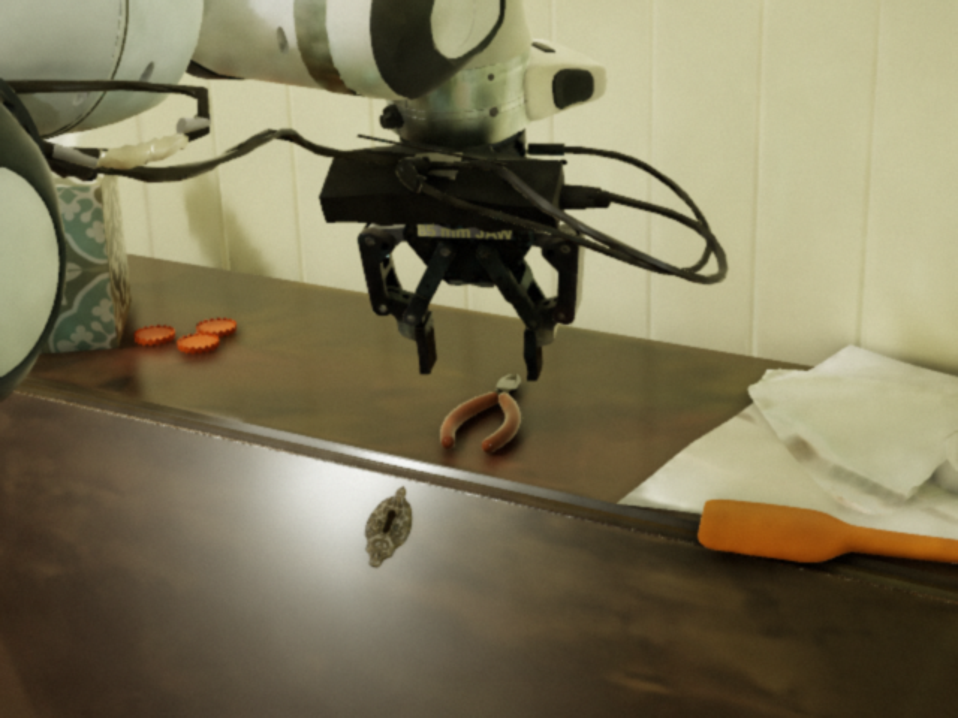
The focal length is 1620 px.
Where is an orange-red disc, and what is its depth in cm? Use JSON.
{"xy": [208, 341], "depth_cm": 125.4}
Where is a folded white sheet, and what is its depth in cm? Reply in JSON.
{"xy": [882, 462], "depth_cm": 99.3}
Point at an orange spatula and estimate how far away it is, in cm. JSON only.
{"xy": [798, 534], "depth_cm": 91.8}
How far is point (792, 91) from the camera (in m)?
1.149
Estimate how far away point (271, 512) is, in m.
1.061
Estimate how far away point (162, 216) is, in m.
1.478
